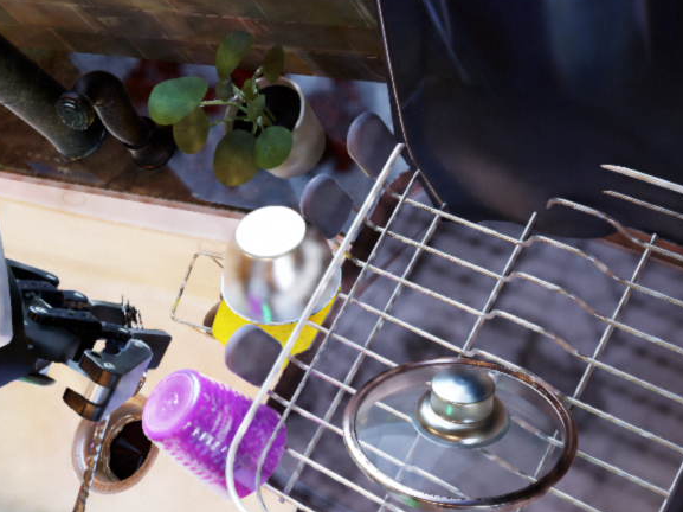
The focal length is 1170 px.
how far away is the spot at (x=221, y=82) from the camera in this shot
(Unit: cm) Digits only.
89.6
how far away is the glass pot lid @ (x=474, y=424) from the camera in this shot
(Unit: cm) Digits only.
74.6
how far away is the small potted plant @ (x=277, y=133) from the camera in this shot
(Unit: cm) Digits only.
93.3
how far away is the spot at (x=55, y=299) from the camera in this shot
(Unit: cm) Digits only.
61.7
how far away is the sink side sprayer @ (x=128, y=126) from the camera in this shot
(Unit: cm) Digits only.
105.4
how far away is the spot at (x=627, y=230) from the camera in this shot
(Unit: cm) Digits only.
85.2
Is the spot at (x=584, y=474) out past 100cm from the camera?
no
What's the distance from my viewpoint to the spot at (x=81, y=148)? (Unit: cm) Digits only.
113.6
